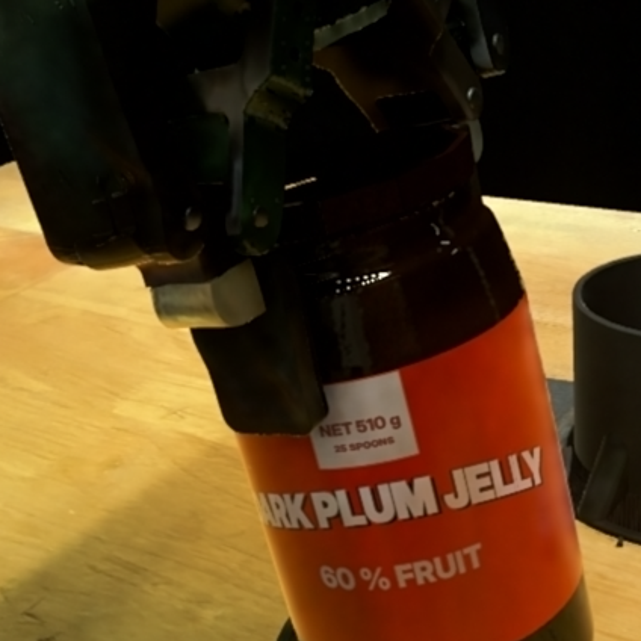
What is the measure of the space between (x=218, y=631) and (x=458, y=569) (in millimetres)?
139

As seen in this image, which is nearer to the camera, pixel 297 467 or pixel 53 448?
pixel 297 467

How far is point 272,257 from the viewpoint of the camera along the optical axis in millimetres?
208

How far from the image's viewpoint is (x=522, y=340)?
0.236 meters

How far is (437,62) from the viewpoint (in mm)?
255

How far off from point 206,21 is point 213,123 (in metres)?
0.018

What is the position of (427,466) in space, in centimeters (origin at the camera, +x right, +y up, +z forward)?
(2.1, -2.9, 22.6)

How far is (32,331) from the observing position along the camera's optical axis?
58.2cm

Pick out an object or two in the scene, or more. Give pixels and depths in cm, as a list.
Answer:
- dark brown container (421, 371): 22.1 cm

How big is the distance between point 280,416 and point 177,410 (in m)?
0.272

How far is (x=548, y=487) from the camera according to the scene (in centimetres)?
24.4

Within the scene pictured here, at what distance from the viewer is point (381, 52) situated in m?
0.254

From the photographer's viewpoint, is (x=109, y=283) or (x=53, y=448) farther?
(x=109, y=283)

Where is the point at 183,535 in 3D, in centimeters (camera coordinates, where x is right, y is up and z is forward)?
(-4.9, -7.7, 39.9)

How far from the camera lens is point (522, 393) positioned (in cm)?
23.6

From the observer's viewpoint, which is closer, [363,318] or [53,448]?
[363,318]

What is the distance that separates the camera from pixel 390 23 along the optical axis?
9.86 inches

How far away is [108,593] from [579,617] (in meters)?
0.176
